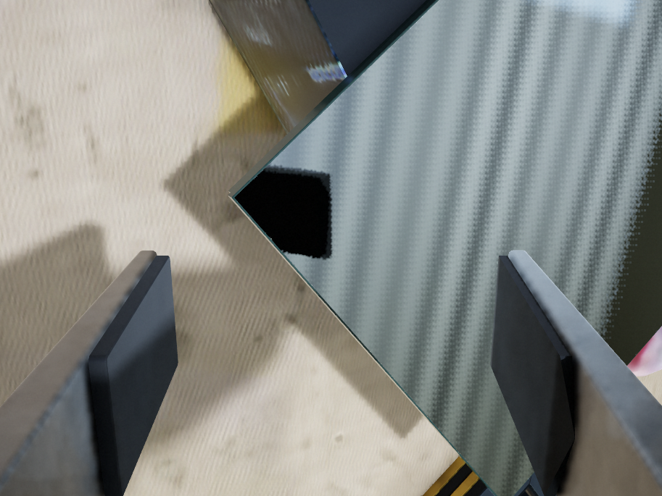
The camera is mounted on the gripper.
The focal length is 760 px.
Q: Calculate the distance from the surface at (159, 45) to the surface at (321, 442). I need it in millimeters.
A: They're about 177 millimeters apart.
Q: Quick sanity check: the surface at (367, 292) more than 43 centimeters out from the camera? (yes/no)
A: no
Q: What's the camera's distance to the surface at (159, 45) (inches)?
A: Roughly 9.8 inches from the viewpoint.
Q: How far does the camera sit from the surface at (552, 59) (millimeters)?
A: The depth is 224 millimeters.
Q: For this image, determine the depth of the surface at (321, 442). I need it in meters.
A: Around 0.325 meters.
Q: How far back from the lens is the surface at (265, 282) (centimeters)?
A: Close to 29.0 centimeters.
